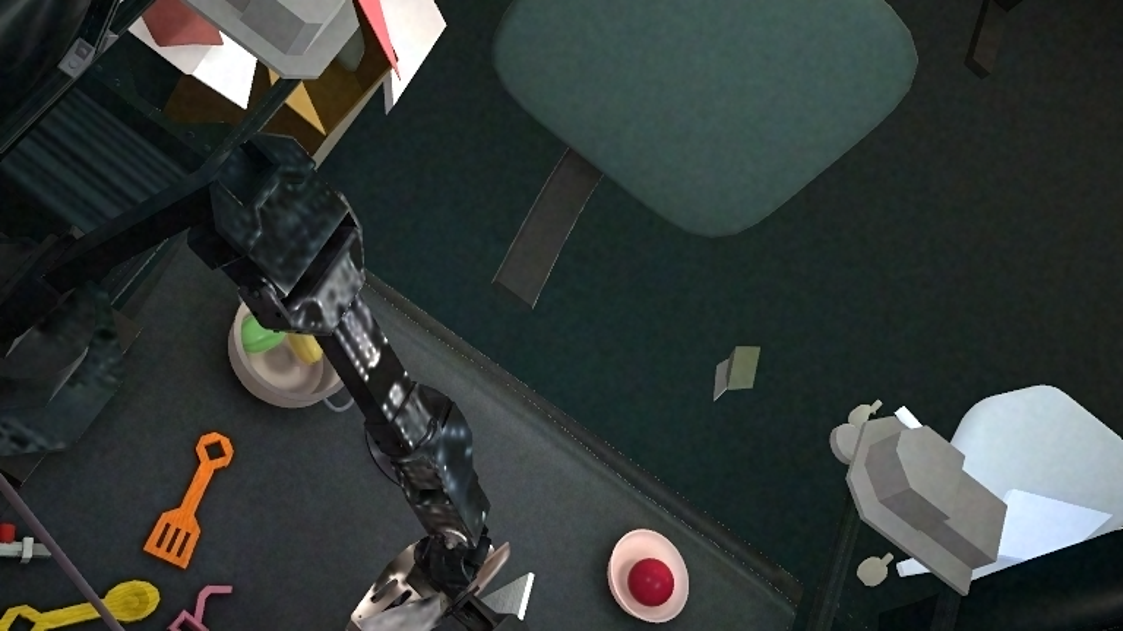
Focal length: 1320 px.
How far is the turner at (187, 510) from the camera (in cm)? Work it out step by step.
Real span: about 13.3 cm
Edges: (163, 560), (225, 436)
Apparent span = sqrt((225 - 163)^2 + (560 - 436)^2) = 139 px
Depth = focal length * real span / apparent span = 1320 * 13.3 / 139 = 126.3 cm
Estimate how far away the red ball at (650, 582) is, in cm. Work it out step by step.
Real span: about 5.2 cm
Edges: (650, 557), (650, 607)
Apparent span = 607 - 557 = 50 px
Depth = focal length * real span / apparent span = 1320 * 5.2 / 50 = 137.3 cm
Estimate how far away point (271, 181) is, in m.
0.86
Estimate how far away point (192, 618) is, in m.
1.17
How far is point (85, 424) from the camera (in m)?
1.17
